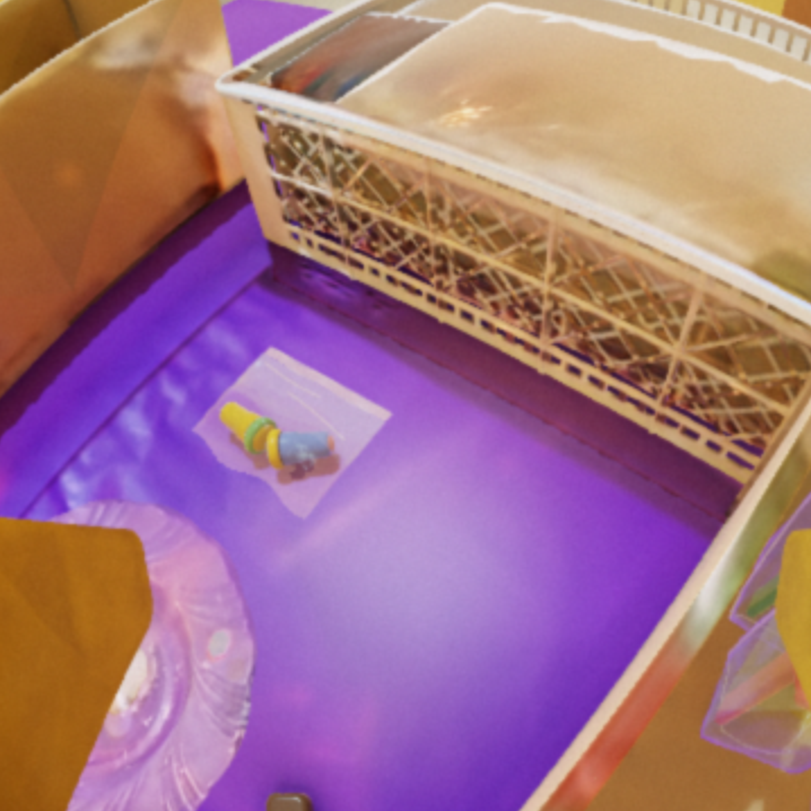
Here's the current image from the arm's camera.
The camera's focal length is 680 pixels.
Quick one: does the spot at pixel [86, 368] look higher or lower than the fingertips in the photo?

Higher.

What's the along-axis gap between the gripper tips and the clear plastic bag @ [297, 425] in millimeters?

266 mm.

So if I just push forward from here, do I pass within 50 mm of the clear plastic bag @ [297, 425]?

No.

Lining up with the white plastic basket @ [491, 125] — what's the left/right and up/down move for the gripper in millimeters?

Right 3 mm, up 126 mm.

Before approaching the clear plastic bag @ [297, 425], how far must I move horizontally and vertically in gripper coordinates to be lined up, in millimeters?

Left 103 mm, down 27 mm.

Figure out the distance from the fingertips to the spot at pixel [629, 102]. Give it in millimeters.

301 mm.

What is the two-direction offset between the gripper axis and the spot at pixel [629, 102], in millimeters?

Right 72 mm, up 143 mm.

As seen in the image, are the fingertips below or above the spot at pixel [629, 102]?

Below.

